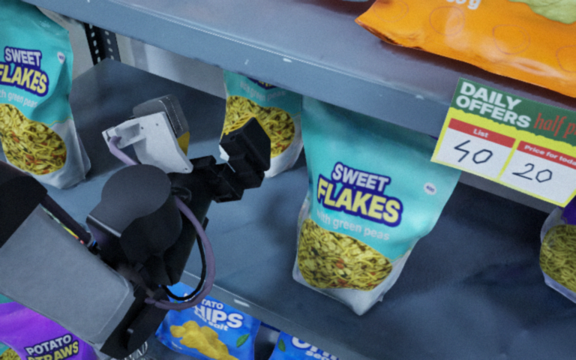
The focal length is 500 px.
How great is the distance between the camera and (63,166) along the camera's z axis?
0.755m

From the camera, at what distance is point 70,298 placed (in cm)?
35.2

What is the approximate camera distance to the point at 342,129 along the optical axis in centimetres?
54.9

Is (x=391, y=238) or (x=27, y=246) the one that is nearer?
(x=27, y=246)

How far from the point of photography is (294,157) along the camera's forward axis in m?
0.844

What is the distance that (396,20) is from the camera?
1.241ft

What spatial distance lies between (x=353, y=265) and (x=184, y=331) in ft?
1.613

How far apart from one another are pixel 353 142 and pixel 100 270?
11.43 inches

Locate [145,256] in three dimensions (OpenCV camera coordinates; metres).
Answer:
(-0.124, 0.067, 0.434)

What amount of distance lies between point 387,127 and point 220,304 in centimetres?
52.3

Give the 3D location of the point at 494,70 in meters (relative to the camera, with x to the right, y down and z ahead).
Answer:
(0.147, -0.078, 0.356)

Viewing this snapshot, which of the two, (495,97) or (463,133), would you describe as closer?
(495,97)

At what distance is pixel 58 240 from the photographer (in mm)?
317

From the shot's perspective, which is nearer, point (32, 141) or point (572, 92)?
point (572, 92)

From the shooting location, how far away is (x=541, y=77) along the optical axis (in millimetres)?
350

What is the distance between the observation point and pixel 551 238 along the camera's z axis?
0.680 metres

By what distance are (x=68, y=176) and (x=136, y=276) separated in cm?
41.7
